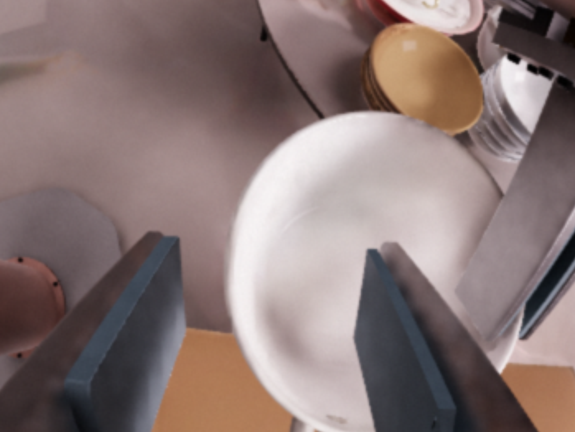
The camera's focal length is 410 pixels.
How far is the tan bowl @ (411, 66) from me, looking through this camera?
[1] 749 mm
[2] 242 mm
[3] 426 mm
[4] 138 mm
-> 3
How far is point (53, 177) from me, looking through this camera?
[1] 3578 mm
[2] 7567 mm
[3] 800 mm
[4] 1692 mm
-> 3
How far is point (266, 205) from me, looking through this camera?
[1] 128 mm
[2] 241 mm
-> 1
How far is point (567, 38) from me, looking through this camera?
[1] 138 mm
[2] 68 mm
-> 2
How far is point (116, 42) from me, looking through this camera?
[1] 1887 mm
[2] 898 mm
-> 2
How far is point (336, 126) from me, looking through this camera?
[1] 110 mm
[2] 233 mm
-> 1
